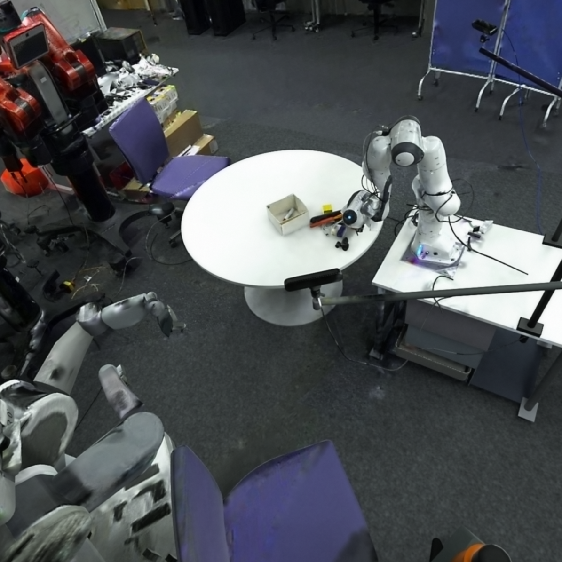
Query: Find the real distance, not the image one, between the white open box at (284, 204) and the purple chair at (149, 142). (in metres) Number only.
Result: 1.34
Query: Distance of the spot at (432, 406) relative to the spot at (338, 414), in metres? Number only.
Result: 0.52
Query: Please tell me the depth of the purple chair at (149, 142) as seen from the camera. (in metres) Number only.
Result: 3.19
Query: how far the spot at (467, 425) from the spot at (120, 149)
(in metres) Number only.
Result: 2.74
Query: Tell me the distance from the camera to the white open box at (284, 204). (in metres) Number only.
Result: 2.50
